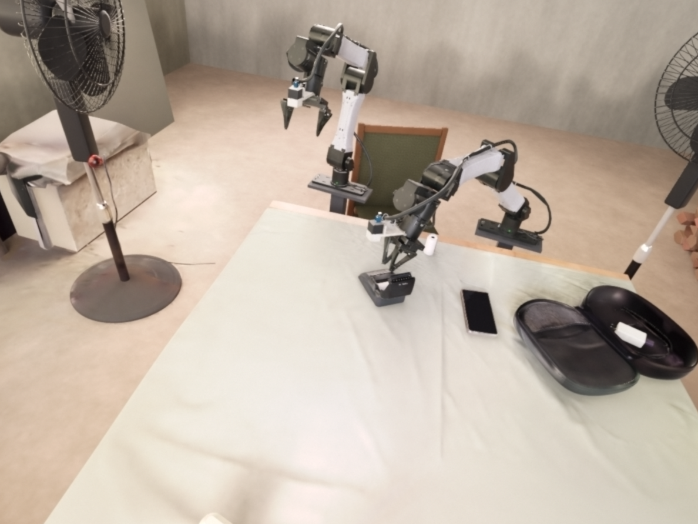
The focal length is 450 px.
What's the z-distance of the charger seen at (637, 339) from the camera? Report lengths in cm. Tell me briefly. Around 116.2 centimeters.
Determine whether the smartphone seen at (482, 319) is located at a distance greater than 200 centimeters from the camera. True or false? false
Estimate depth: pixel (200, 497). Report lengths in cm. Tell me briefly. 76.1 centimeters.
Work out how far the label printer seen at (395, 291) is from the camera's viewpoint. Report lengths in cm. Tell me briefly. Depth: 111.7 centimeters.
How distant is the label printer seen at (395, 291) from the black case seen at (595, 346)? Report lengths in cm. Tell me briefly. My estimate is 51.9 centimeters.
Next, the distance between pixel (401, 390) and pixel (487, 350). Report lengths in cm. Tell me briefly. They're about 26.8 centimeters apart.
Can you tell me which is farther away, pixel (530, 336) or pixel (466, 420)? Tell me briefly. It's pixel (530, 336).
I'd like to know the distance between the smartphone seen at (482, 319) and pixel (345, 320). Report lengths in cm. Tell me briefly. Estimated: 35.9 centimeters.
